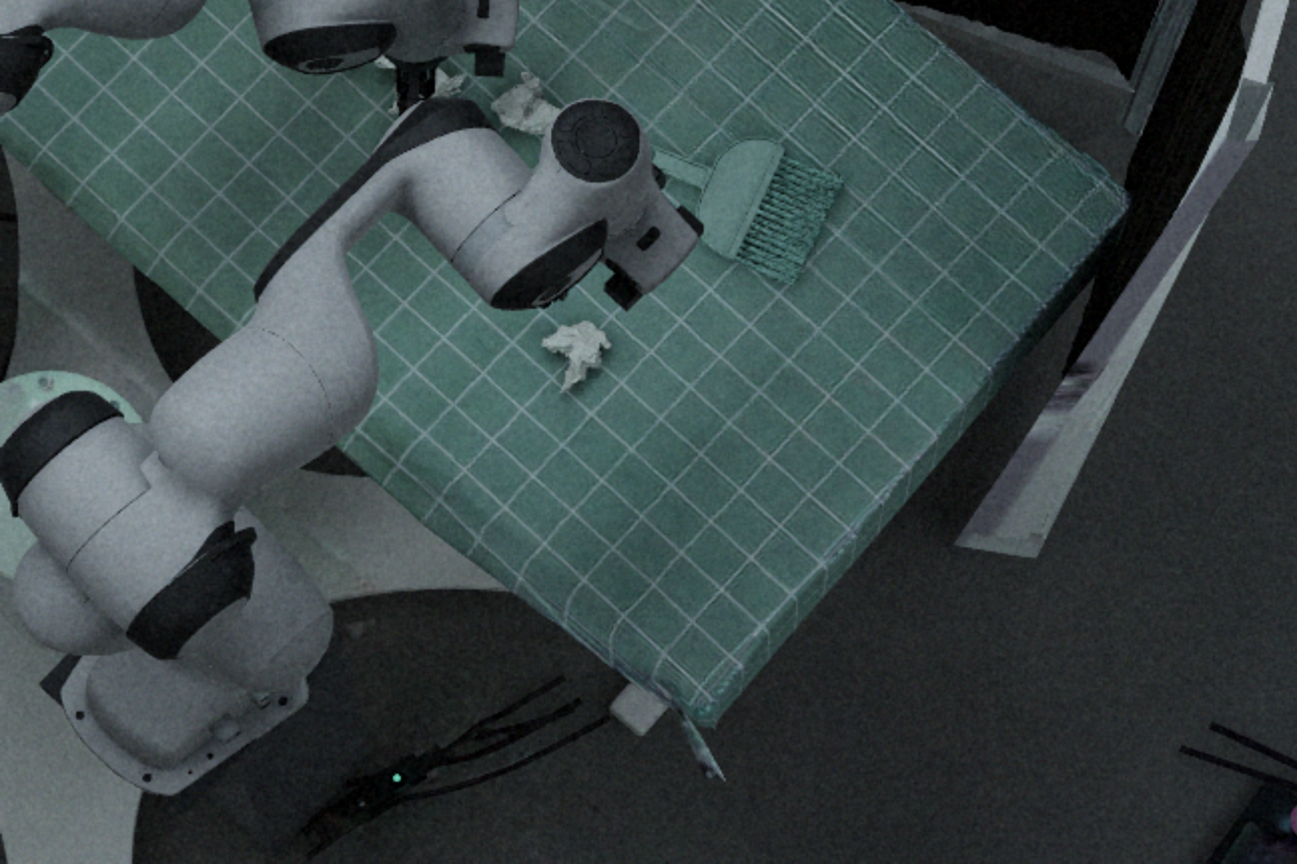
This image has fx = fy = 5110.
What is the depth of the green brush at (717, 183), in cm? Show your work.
Actual size: about 16.5 cm
Edges: (655, 154), (821, 233)
Size in pixels = sqrt((821 - 655)^2 + (233 - 154)^2) = 184 px
Distance from the camera = focal length * actual size / size in pixels = 5110 * 16.5 / 184 = 458.2 cm
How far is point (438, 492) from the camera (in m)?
4.492
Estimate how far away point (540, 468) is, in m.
4.492
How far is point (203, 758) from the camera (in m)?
4.394
